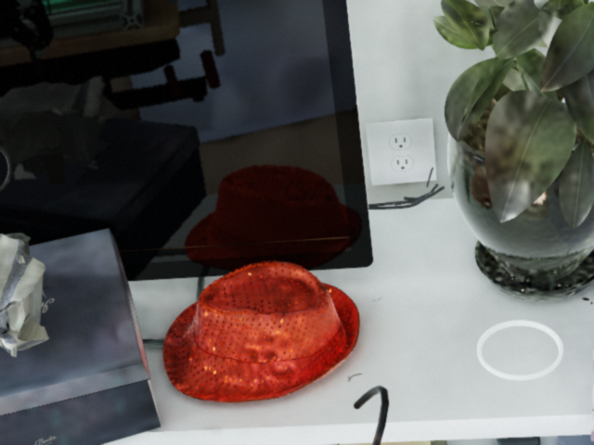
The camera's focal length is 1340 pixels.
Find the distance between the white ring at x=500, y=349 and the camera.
1.71 meters

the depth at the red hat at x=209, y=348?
1.70 meters

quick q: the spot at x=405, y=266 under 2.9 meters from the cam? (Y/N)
Y

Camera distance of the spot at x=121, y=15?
1.62 meters

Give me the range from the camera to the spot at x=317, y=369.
1.71 meters

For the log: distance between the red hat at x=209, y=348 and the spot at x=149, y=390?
0.11 meters

